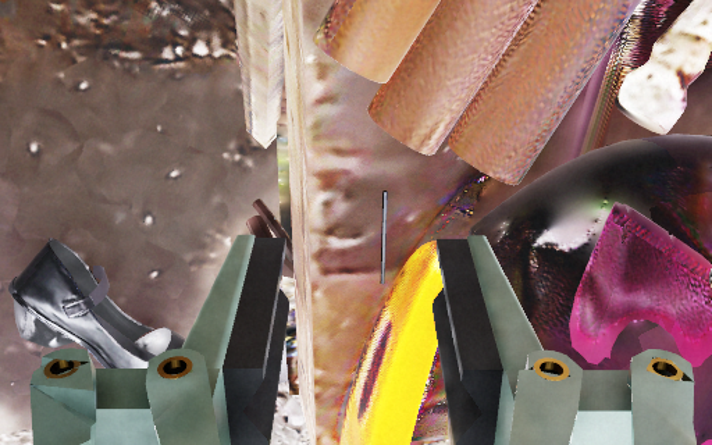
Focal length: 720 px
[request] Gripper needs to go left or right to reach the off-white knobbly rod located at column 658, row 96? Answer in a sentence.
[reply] To reach the off-white knobbly rod located at column 658, row 96, the hand has to go right.
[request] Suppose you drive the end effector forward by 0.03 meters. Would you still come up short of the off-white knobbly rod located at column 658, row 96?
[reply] Yes.
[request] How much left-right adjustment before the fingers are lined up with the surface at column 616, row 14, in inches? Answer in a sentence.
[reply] The off-center distance of the surface at column 616, row 14 from the gripper centerline is 2.8 inches right.
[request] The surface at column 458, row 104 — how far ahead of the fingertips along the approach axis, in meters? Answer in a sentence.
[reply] The surface at column 458, row 104 lies ahead of the gripper tips, along the gripper axis, by 0.040 meters.
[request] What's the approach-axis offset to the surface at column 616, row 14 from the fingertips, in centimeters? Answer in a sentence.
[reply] In the pointing direction, the distance still to close between the jaws and the surface at column 616, row 14 is 4.6 centimeters.
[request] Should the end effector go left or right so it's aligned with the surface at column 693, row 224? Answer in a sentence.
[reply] Aligning the TCP with the surface at column 693, row 224 requires a shift to the right.
